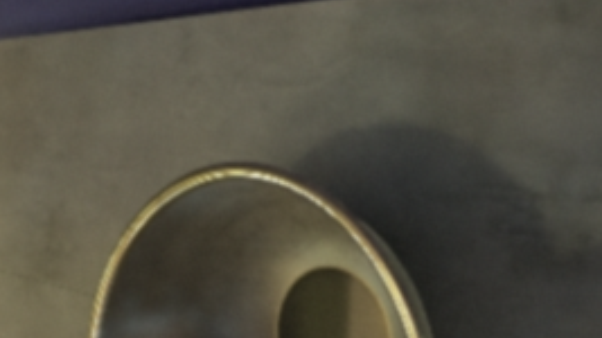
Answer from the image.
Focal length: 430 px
What depth does the camera see the spot at column 497, row 116 at? Round it. -> The camera is 8 inches from the spot at column 497, row 116.
Guess how far the spot at column 161, row 34 is from the lens. Round it. -> Looks like 15 inches.
What distance is the spot at column 158, row 149 from the camera at? Round it. -> 15 inches, roughly.
depth of the spot at column 305, row 59
Round it. -> Approximately 11 inches.
How far is the spot at column 474, row 163 away from the spot at column 497, row 116? Round it. -> About 1 inch apart.
